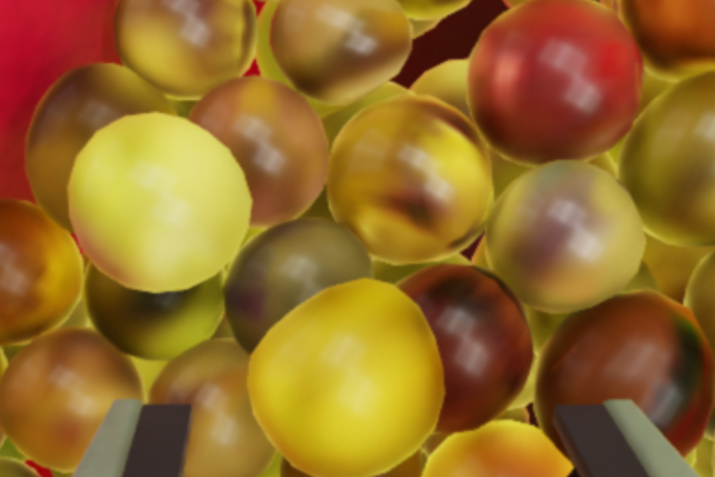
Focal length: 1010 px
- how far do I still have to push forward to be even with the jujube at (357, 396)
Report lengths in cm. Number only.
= 1.2
